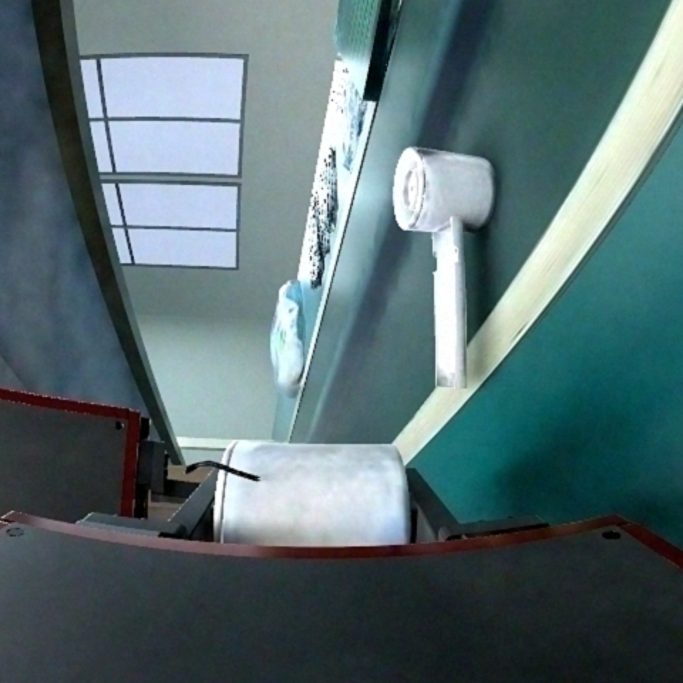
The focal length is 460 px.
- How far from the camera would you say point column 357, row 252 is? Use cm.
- The camera is 67.8 centimetres from point column 357, row 252.
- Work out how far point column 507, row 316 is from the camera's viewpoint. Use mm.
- Close to 273 millimetres.
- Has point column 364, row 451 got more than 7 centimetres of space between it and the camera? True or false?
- true
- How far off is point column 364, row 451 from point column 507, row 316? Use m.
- Roughly 0.167 metres.
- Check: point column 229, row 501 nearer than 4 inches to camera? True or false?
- false
